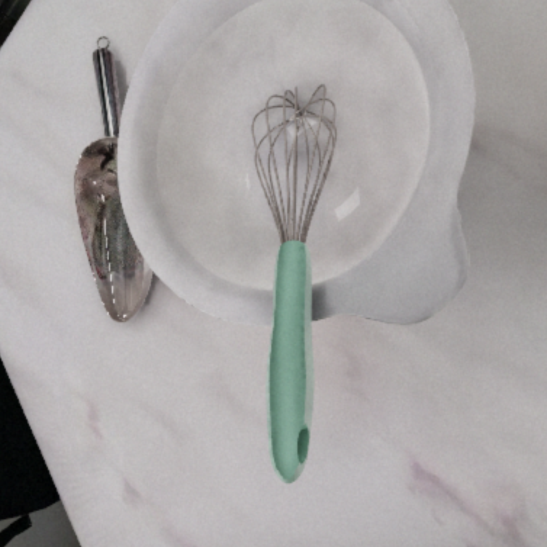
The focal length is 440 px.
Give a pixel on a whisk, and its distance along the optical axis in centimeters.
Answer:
[286,404], 19.1 centimeters

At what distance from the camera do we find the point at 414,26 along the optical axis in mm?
234

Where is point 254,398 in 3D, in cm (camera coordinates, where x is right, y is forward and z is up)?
(-1.9, 40.3, -11.8)

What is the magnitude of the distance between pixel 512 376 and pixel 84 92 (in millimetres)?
496

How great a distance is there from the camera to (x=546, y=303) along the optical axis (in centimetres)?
32.0

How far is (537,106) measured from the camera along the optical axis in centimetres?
32.4

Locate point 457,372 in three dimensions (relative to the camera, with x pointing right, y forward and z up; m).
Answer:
(0.136, 0.340, -0.075)

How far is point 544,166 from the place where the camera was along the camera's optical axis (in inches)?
12.67

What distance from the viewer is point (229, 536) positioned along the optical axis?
0.41 metres

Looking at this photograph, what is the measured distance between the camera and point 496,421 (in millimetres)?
330

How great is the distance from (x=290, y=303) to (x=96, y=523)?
16.99 inches

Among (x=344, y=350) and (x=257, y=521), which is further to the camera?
(x=257, y=521)

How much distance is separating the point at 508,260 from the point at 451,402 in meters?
0.11

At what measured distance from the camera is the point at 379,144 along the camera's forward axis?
349 millimetres

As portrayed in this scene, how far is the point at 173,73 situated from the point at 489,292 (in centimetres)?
27.0

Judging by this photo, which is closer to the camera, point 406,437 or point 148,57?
point 148,57

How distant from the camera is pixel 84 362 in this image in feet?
1.59

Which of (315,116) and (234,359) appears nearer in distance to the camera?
(315,116)
